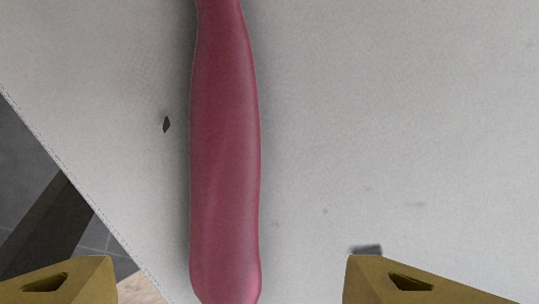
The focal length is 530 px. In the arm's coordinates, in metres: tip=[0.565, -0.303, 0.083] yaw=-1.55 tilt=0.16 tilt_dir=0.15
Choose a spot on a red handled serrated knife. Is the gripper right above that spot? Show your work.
Red handled serrated knife: pixel (230, 290)
Where the gripper would land: (237, 157)
Offset right in the image ≈ -0.002 m
Offset up in the image ≈ -0.043 m
Image right, in the arm's axes = (cos(yaw), sin(yaw)) = (cos(-1.55), sin(-1.55)) = (0.021, -1.000)
Image up, in the arm's axes = (-sin(yaw), cos(yaw)) = (1.000, 0.021)
Move = offset right × image right + offset up × image up = -0.002 × (0.021, -1.000) + (-0.043) × (1.000, 0.021) = (-0.043, 0.001) m
Target = tip + move = (0.565, -0.303) + (-0.043, 0.001) = (0.522, -0.302) m
Length of the move = √((-0.043)² + 0.001²) = 0.043 m
Lined up (within 0.02 m)? 0.043 ≥ 0.02, so no
